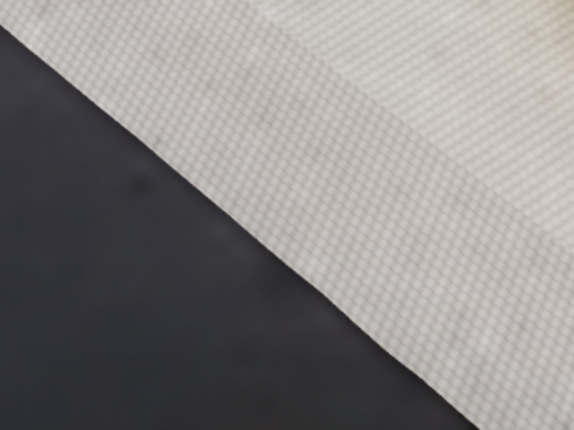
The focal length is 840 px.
Question: Give the depth of point (280,25) relative to the camera.
Answer: 7.8 inches

Question: Camera-to-point (152,18) range?
Answer: 7.8 inches

Question: From where this photo was taken, how far away is point (384,327)?
Answer: 7.0 inches

Question: What is the Euclidean distance between point (384,327) and point (280,25)?
Answer: 2.9 inches

